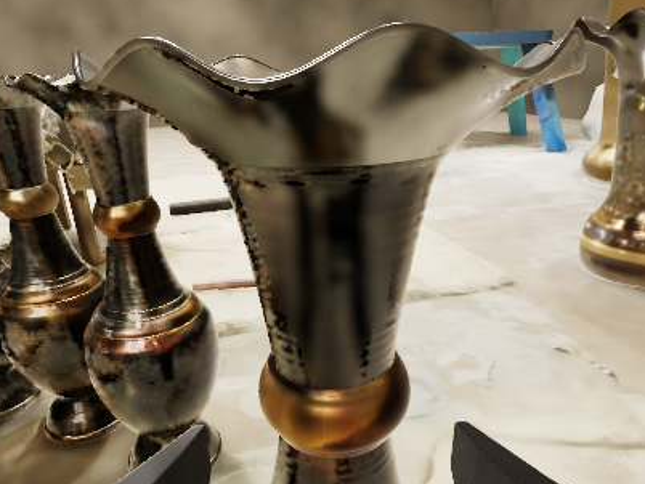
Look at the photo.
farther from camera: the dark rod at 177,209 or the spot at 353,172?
For the dark rod at 177,209 versus the spot at 353,172, the deeper object is the dark rod at 177,209.
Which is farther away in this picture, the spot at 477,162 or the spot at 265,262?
Comparing the spot at 265,262 and the spot at 477,162, the more distant object is the spot at 477,162.
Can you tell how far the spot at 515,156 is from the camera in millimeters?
Seen from the camera, the spot at 515,156 lies at a depth of 1777 mm.
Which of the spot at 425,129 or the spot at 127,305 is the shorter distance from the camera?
When the spot at 425,129 and the spot at 127,305 are compared by distance to the camera, the closer is the spot at 425,129.
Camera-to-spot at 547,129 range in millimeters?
Looking through the camera, the spot at 547,129 is about 1810 mm away.
